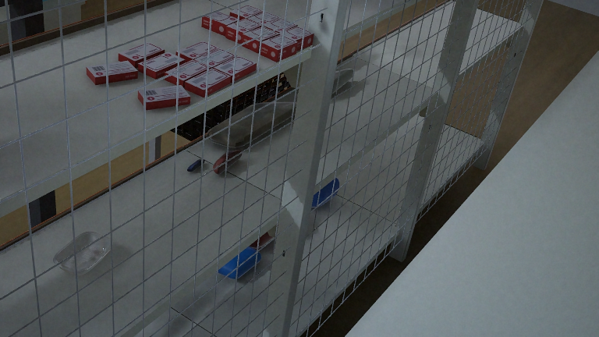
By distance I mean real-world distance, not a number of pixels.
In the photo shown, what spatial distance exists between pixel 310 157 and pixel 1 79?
1.900 ft

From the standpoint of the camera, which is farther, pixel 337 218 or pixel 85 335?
pixel 337 218

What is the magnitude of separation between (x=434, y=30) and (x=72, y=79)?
1617 mm

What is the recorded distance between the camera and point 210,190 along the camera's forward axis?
1457mm

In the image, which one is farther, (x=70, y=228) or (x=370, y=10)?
(x=370, y=10)

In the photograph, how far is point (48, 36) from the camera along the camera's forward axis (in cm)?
111.5

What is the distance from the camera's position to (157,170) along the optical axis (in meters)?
1.491

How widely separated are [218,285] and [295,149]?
0.717 metres

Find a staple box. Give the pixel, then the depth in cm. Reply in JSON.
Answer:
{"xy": [129, 70], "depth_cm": 104.2}

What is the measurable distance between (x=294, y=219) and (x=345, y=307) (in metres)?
0.759

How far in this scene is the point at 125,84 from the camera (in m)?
1.033

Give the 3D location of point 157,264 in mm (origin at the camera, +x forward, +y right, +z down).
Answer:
(1251, -253, 172)

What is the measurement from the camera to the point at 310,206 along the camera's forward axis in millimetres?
1440

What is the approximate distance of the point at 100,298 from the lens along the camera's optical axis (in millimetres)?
1166

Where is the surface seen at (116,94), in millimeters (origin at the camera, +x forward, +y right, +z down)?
(1006, -262, -107)

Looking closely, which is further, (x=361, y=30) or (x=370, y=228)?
(x=370, y=228)

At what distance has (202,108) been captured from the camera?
40.82 inches

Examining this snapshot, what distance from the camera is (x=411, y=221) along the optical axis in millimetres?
2240
